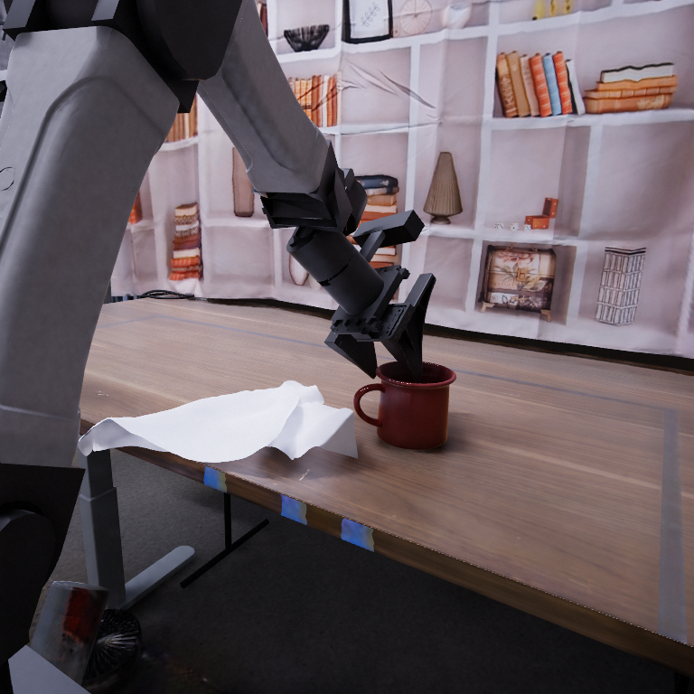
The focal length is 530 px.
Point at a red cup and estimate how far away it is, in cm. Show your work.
Pixel: (408, 408)
Edge pixels: (354, 396), (448, 410)
Apparent size = √((448 - 354)² + (410 - 396)²) = 95 px
Actual size ≈ 10.7 cm
Distance = focal length · actual size / apparent size = 530 · 10.7 / 95 = 59.7 cm
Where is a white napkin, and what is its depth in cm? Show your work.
Pixel: (249, 420)
Edge pixels: (94, 425), (354, 418)
Apparent size = √((354 - 94)² + (425 - 418)²) = 260 px
Actual size ≈ 28.7 cm
Distance = focal length · actual size / apparent size = 530 · 28.7 / 260 = 58.5 cm
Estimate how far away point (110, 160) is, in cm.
25.3
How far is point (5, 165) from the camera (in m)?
0.232
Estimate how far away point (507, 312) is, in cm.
104.2
